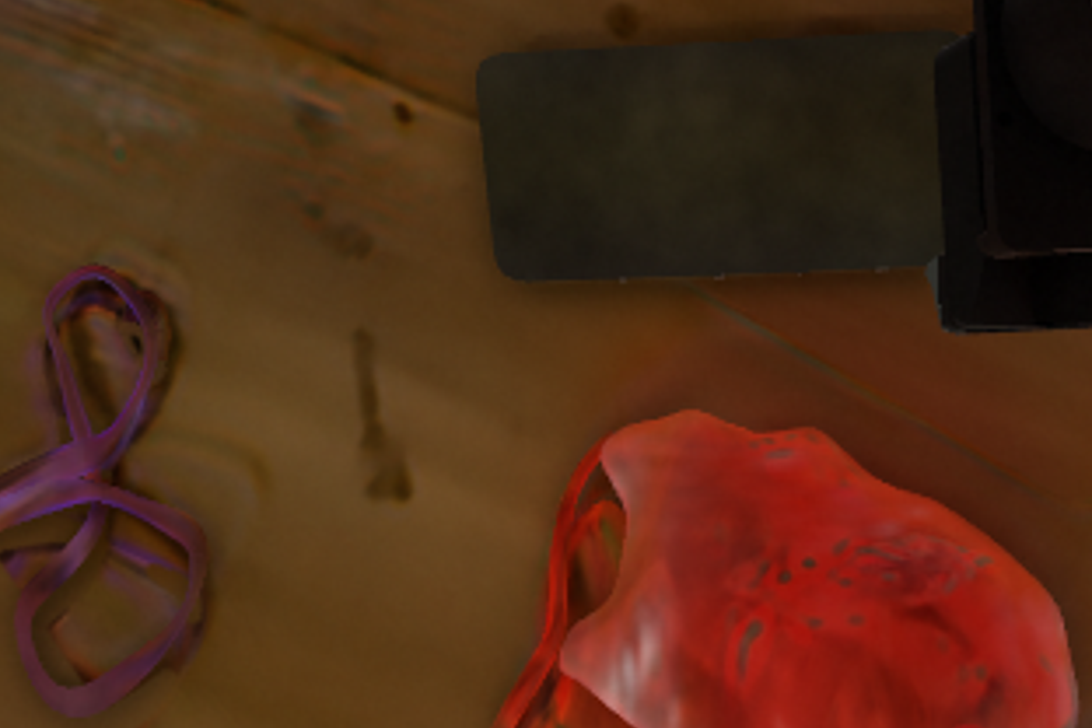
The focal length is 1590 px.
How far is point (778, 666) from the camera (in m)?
0.509
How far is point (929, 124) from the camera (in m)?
0.539
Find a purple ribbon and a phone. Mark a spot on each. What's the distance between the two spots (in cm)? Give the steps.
Purple ribbon: at (8, 495), depth ≈ 58.5 cm
Phone: at (677, 197), depth ≈ 54.8 cm
Difference across the image ≈ 26.8 cm
Depth difference = 58.5 − 54.8 = 3.7 cm
Distance = √(difference across the image² + depth difference²) = √(26.8² + 3.7²) = 27.1 cm
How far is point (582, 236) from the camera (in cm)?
55.2
